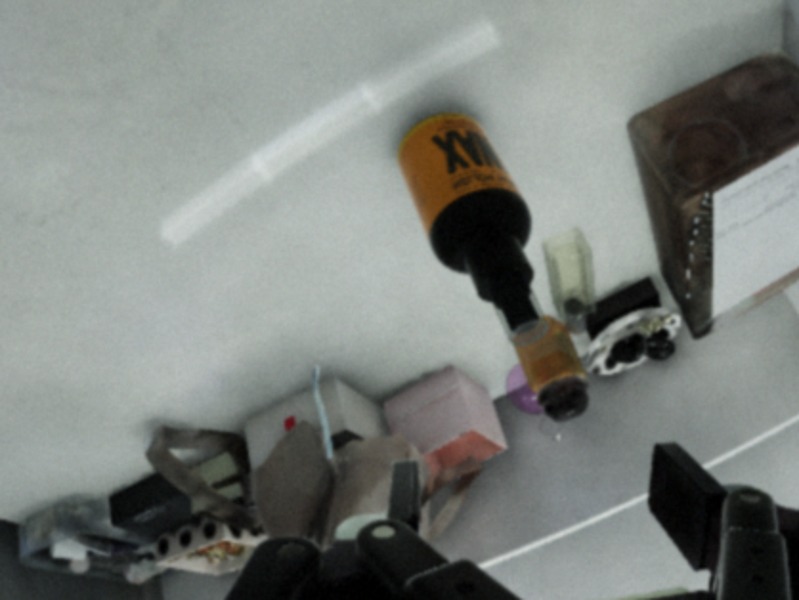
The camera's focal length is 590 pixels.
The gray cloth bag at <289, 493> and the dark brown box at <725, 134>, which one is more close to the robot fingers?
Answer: For the gray cloth bag at <289, 493> versus the dark brown box at <725, 134>, the item nearer the tool tip is the dark brown box.
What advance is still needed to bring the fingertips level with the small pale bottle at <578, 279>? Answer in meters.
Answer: The fingertips would come level with the small pale bottle at <578, 279> after a forward move of 0.26 m.
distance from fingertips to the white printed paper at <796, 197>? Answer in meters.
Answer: Distance from the fingertips to the white printed paper: 0.28 m.
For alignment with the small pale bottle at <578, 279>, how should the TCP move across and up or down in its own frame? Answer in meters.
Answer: Aligning the claw with the small pale bottle at <578, 279> in gripper coordinates takes 0.08 m to the right and 0.03 m up.
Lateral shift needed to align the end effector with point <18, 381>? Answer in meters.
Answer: The arm's lateral step to align the jaws with point <18, 381> is 0.32 m to the left.
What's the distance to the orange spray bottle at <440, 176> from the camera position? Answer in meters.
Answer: In camera coordinates, the orange spray bottle at <440, 176> has a depth of 0.26 m.
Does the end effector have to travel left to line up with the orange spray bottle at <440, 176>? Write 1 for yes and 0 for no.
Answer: 1
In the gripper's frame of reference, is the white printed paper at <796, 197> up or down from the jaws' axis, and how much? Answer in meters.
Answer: In the gripper frame, the vertical correction needed to align with the white printed paper at <796, 197> is 0.10 m up.
